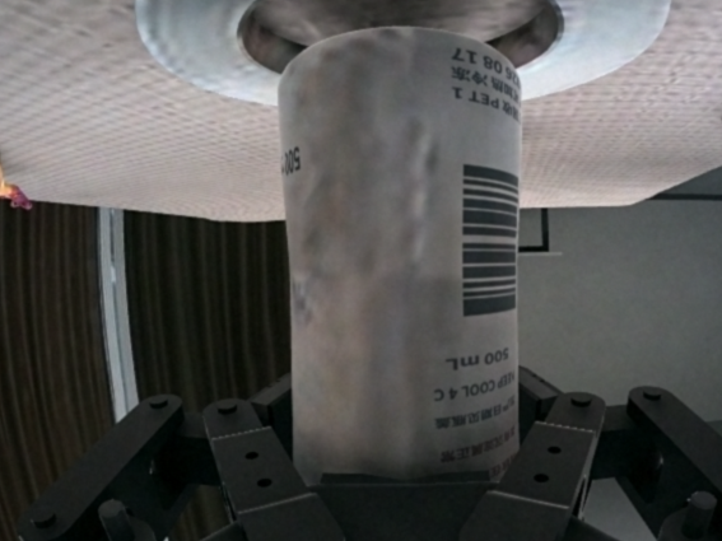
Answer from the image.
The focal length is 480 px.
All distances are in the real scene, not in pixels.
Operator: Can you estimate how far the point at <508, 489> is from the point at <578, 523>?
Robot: About 0.013 m.
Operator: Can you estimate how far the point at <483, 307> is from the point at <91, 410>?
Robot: About 0.861 m.
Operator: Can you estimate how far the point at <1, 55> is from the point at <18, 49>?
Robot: About 0.008 m.
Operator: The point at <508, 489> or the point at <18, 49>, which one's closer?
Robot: The point at <508, 489>.
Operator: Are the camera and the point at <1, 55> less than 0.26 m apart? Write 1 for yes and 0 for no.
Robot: 1
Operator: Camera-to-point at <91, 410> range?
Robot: About 0.744 m.
